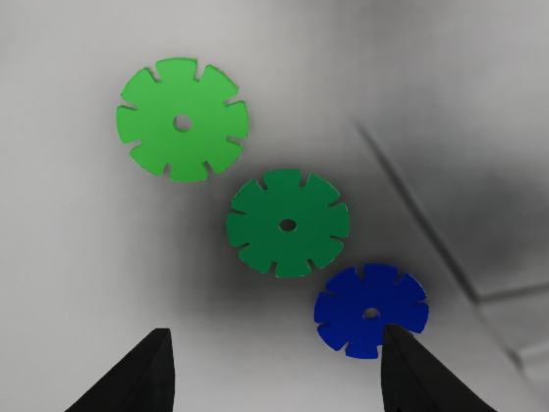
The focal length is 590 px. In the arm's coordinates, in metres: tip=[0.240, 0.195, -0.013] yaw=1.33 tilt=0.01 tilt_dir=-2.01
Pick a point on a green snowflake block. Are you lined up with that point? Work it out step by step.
Green snowflake block: pixel (286, 206)
Where the gripper would land: (278, 225)
Gap right in the image ≈ 0.003 m
Gap up in the image ≈ 0.006 m
Image right, in the arm's axes = (cos(yaw), sin(yaw)) = (cos(1.33), sin(1.33)) = (0.238, 0.971)
Image up, in the arm's axes = (-sin(yaw), cos(yaw)) = (-0.971, 0.238)
Move = gap right × image right + gap up × image up = 0.003 × (0.238, 0.971) + 0.006 × (-0.971, 0.238) = (-0.005, 0.004) m
Goal = tip + move = (0.240, 0.195) + (-0.005, 0.004) = (0.235, 0.199) m
Distance to move = √((-0.005)² + 0.004²) = 0.006 m
Lined up (within 0.02 m)? 0.006 < 0.02, so yes
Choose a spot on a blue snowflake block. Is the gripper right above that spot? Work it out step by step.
Blue snowflake block: pixel (340, 318)
Where the gripper would land: (278, 225)
Gap right in the image ≈ 0.018 m
Gap up in the image ≈ -0.031 m
Image right, in the arm's axes = (cos(yaw), sin(yaw)) = (cos(1.33), sin(1.33)) = (0.238, 0.971)
Image up, in the arm's axes = (-sin(yaw), cos(yaw)) = (-0.971, 0.238)
Move = gap right × image right + gap up × image up = 0.018 × (0.238, 0.971) + (-0.031) × (-0.971, 0.238) = (0.034, 0.010) m
Goal = tip + move = (0.240, 0.195) + (0.034, 0.010) = (0.274, 0.205) m
Distance to move = √(0.034² + 0.010²) = 0.035 m
Lined up (within 0.02 m)? 0.035 ≥ 0.02, so no
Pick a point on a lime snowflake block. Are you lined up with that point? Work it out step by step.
Lime snowflake block: pixel (154, 100)
Where the gripper would land: (278, 225)
Gap right in the image ≈ -0.029 m
Gap up in the image ≈ 0.035 m
Image right, in the arm's axes = (cos(yaw), sin(yaw)) = (cos(1.33), sin(1.33)) = (0.238, 0.971)
Image up, in the arm's axes = (-sin(yaw), cos(yaw)) = (-0.971, 0.238)
Move = gap right × image right + gap up × image up = -0.029 × (0.238, 0.971) + 0.035 × (-0.971, 0.238) = (-0.041, -0.020) m
Goal = tip + move = (0.240, 0.195) + (-0.041, -0.020) = (0.199, 0.175) m
Distance to move = √((-0.041)² + (-0.020)²) = 0.046 m
Lined up (within 0.02 m)? 0.046 ≥ 0.02, so no
